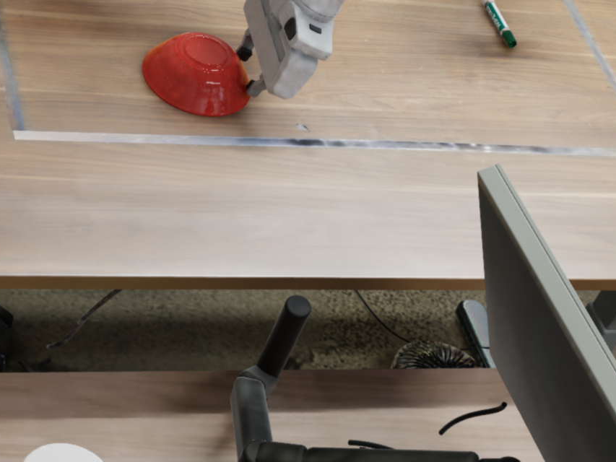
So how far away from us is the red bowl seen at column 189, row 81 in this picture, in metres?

2.15 m

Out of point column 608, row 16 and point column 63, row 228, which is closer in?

Point column 63, row 228

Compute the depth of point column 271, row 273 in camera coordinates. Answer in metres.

1.98 m

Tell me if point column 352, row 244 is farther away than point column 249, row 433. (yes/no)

Yes

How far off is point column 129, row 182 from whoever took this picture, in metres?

2.02 m

